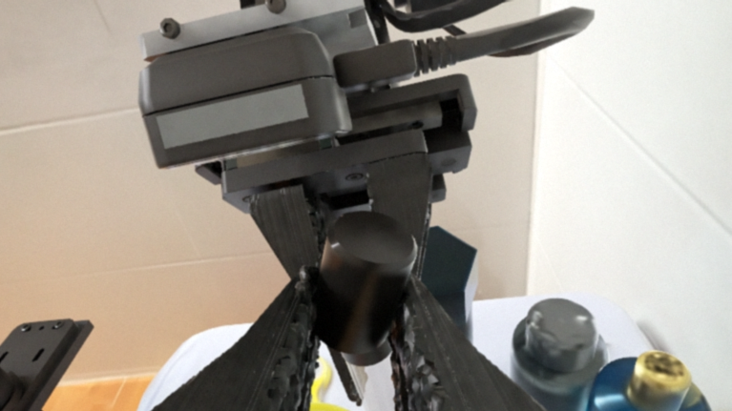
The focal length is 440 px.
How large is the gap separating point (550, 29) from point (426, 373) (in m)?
0.09

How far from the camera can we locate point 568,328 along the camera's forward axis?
0.934 feet

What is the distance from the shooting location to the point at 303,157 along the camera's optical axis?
14.8 cm

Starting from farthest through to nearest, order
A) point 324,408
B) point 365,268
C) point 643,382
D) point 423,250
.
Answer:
point 324,408 → point 643,382 → point 423,250 → point 365,268

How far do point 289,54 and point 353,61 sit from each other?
1.8 cm

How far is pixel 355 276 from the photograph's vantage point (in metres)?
0.08

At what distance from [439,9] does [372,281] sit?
5.27 inches

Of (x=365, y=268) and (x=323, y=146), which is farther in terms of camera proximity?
(x=323, y=146)

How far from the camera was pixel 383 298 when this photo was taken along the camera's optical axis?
84mm

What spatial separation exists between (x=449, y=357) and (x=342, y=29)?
0.271 ft

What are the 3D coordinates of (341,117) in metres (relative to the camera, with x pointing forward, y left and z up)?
(0.093, 0.005, 0.019)

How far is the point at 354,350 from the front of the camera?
0.302ft

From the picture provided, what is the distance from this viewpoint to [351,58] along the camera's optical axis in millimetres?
100

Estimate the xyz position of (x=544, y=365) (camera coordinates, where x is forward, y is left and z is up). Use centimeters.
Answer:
(29.1, -11.8, -10.6)

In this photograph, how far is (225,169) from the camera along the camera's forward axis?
0.15 m

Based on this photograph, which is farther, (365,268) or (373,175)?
(373,175)

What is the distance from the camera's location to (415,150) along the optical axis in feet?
0.47
